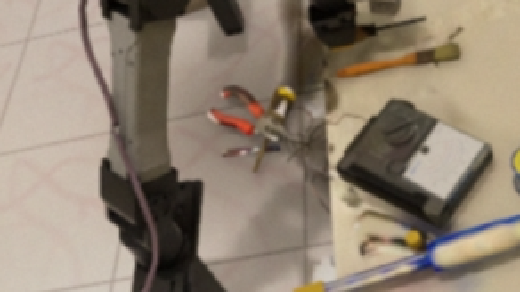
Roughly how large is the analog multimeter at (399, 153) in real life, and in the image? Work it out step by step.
Physical size ≈ 16.8 cm
Opposite edges: (358, 131), (470, 190)
Size in the image = √((470 - 358)² + (190 - 131)²) = 127 px
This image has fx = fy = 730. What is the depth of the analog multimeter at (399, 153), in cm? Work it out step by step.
Distance = focal length · physical size / size in the image = 730 · 16.8 / 127 = 96.6 cm
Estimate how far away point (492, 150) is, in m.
0.910
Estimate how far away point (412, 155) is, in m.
0.920
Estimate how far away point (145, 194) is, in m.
0.824
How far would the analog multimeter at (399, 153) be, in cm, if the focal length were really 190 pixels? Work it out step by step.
Distance = focal length · physical size / size in the image = 190 · 16.8 / 127 = 25.1 cm
